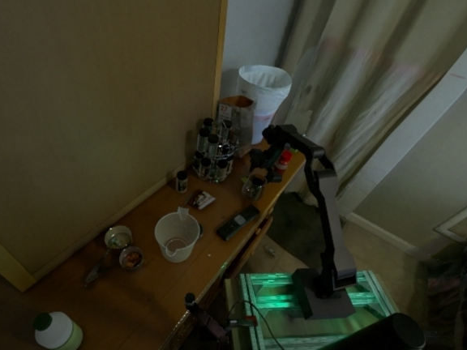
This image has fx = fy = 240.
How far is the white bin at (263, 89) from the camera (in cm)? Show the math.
True size ≈ 22.0 cm
Edge pixels: (237, 82), (286, 95)
Apparent size = sqrt((286 - 237)^2 + (95 - 82)^2) = 51 px
Distance = focal length * true size / apparent size = 240 * 22.0 / 51 = 103.5 cm
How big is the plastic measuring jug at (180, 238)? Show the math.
True size ≈ 14.5 cm
Edge pixels: (165, 215), (190, 254)
Apparent size = sqrt((190 - 165)^2 + (254 - 215)^2) = 46 px
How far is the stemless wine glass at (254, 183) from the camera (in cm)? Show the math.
True size ≈ 11.6 cm
Edge pixels: (250, 201), (257, 173)
Apparent size = sqrt((257 - 250)^2 + (201 - 173)^2) = 29 px
Distance = focal length * true size / apparent size = 240 * 11.6 / 29 = 96.0 cm
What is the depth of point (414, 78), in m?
1.265
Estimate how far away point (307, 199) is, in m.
2.054
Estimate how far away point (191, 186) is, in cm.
102.4
